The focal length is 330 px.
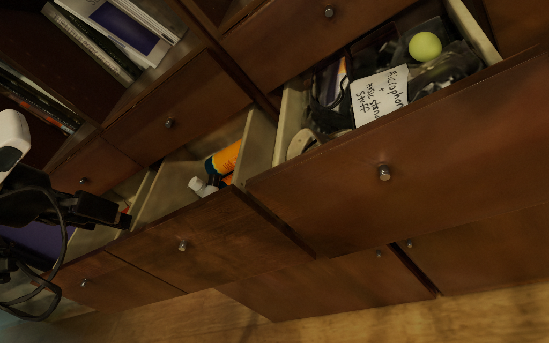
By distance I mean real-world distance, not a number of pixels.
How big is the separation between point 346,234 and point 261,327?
1207 millimetres

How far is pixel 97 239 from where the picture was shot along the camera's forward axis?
0.97m

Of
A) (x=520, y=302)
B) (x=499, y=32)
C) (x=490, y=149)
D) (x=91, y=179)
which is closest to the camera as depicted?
(x=490, y=149)

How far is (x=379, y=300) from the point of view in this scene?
3.944ft

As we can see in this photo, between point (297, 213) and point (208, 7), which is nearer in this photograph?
point (297, 213)

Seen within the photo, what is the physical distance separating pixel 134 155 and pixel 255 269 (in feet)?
1.28

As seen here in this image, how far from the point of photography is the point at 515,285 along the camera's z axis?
3.335 feet

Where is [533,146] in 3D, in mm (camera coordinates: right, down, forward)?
(277, -27, 359)

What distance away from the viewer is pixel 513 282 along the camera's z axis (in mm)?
1004

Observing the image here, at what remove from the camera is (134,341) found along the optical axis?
210.3 centimetres

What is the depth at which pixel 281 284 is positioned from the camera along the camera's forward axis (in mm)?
1194

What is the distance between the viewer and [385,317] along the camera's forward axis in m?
1.21

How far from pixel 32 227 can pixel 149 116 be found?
181.8cm

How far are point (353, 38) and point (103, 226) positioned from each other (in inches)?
34.59

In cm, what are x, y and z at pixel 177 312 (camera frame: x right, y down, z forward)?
(-58.3, 84.3, 200.5)

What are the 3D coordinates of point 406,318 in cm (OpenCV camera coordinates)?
(45.9, 51.3, 116.7)

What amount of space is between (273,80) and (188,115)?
196 mm

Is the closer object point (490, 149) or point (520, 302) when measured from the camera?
point (490, 149)

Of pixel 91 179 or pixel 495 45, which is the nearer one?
pixel 495 45

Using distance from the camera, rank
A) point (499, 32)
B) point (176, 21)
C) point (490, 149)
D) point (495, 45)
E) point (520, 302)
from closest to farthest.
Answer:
point (490, 149) < point (499, 32) < point (495, 45) < point (176, 21) < point (520, 302)

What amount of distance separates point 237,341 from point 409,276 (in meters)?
0.93

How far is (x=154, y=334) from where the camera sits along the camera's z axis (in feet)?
6.61

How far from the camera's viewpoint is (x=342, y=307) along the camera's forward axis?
50.54 inches
